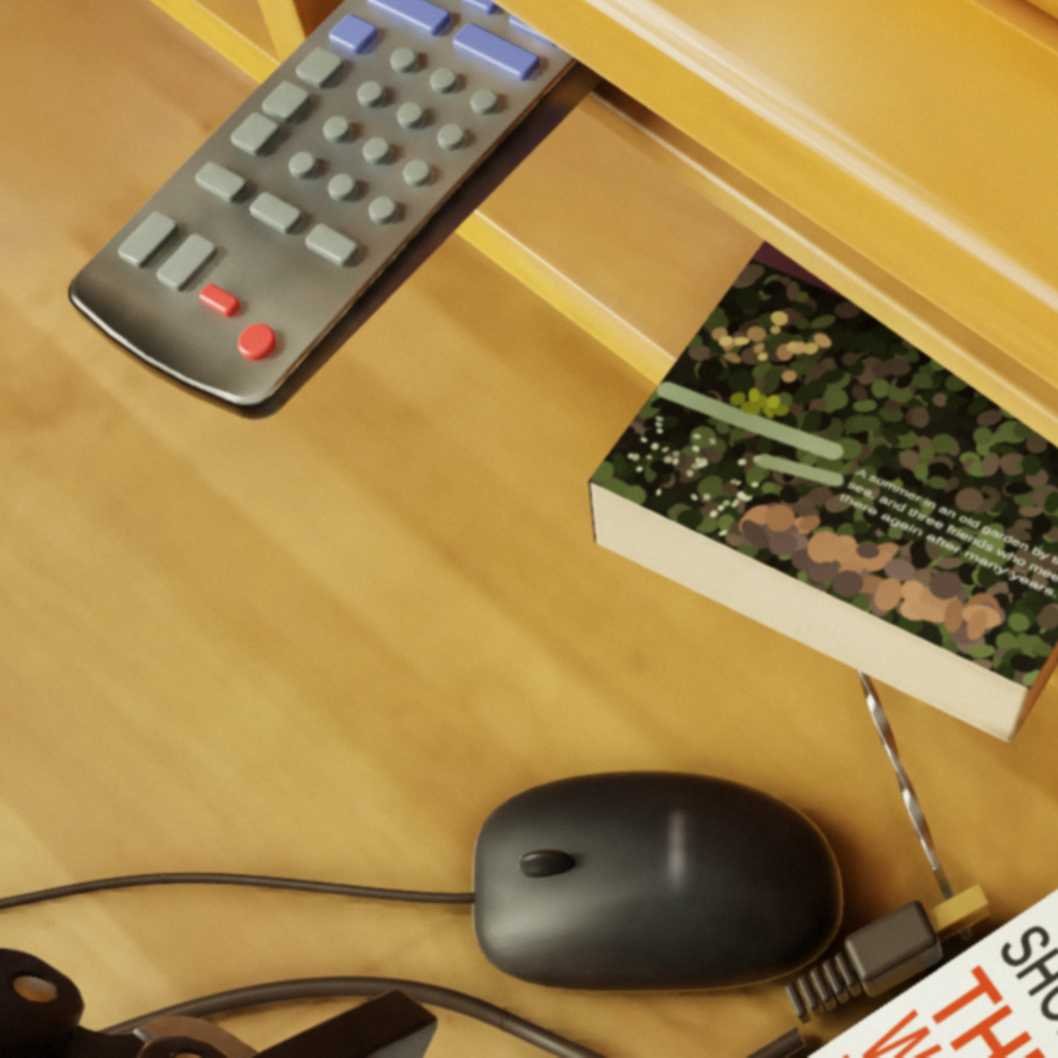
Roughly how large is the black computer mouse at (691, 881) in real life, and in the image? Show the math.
Physical size ≈ 10.2 cm
Endpoints: (473, 881), (841, 881)
Apparent size = 841 − 473 = 368 px
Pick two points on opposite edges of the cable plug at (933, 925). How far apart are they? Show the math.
Physical size ≈ 3.9 cm
Endpoints: (855, 969), (985, 897)
Apparent size = √((985 − 855)² + (969 − 897)²) = 149 px
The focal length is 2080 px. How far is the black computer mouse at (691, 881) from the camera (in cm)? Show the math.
Distance = focal length × physical size / apparent size = 2080 × 10.2 / 368 = 57.7 cm
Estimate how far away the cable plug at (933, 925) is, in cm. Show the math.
Distance = focal length × physical size / apparent size = 2080 × 3.9 / 149 = 54.4 cm
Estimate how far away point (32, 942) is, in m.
0.587
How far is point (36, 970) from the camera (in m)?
0.225
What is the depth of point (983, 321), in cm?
24.5
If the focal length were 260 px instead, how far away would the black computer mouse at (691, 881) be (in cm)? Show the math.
Distance = focal length × physical size / apparent size = 260 × 10.2 / 368 = 7.2 cm
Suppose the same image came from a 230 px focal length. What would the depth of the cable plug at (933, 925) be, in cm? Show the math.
Distance = focal length × physical size / apparent size = 230 × 3.9 / 149 = 6.0 cm
